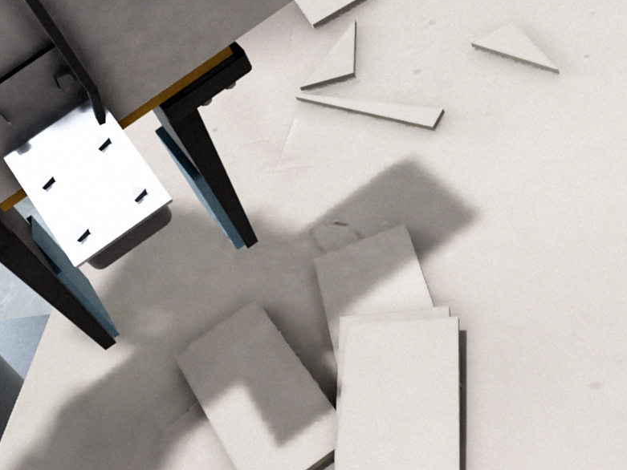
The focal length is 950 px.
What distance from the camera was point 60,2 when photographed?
0.21m

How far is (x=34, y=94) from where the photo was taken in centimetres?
21.7

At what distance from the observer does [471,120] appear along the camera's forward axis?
369 millimetres

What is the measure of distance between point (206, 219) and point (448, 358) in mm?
136

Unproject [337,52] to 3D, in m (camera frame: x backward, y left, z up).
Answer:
(-0.423, -0.011, 0.082)

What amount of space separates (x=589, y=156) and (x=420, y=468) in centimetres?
12.9

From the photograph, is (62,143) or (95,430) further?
(95,430)

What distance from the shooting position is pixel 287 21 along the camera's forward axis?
45.9 cm

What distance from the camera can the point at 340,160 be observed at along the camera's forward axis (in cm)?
38.3

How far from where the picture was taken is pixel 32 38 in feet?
0.69

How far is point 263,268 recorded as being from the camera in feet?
1.19

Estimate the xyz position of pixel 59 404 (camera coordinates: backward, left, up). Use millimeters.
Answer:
(-356, 96, -64)

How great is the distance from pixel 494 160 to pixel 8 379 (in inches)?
16.52

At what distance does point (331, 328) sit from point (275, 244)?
54mm

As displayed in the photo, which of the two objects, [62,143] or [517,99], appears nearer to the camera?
[62,143]

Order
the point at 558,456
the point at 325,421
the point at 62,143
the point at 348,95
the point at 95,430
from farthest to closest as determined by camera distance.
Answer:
1. the point at 348,95
2. the point at 95,430
3. the point at 325,421
4. the point at 558,456
5. the point at 62,143

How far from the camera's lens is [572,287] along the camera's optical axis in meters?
0.30
